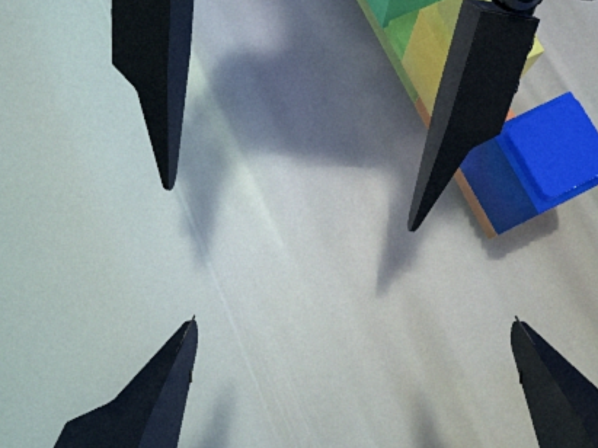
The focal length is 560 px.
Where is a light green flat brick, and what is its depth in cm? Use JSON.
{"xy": [395, 41], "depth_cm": 23.0}
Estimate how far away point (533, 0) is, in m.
0.110
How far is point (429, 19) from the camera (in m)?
0.190
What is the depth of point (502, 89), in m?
0.123
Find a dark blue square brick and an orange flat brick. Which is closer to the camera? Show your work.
Dark blue square brick: pixel (557, 163), depth ≈ 17.4 cm
Orange flat brick: pixel (483, 224), depth ≈ 22.0 cm
Depths: 17.4 < 22.0
Answer: dark blue square brick
